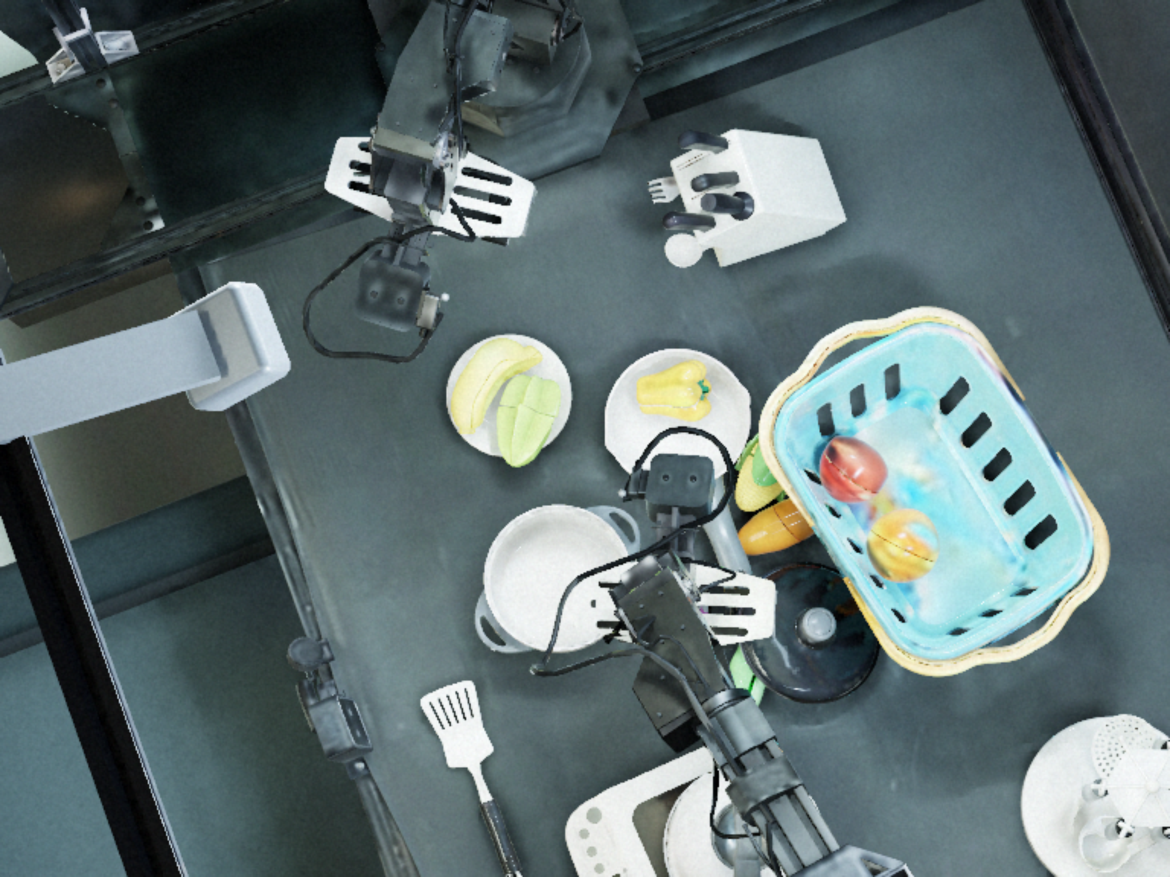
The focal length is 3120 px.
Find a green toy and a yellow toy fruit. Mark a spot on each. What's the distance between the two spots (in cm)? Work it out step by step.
Green toy: at (521, 439), depth: about 248.6 cm
Yellow toy fruit: at (505, 364), depth: about 250.4 cm
Offset across the image: about 6.1 cm
Depth offset = 250.4 - 248.6 = 1.8 cm
Straight-line distance = sqrt(offset across the image^2 + depth offset^2) = sqrt(6.1^2 + 1.8^2) = 6.4 cm
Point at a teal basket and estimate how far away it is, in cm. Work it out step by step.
Pixel: (990, 544)
Edge pixels: (832, 332), (1035, 650)
Size in pixels = sqrt((1035 - 832)^2 + (650 - 332)^2) = 377 px
Actual size: about 28.9 cm
Distance = focal length * actual size / size in pixels = 3120 * 28.9 / 377 = 239.2 cm
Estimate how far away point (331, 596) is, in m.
2.51
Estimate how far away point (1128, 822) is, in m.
2.27
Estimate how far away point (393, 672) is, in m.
2.50
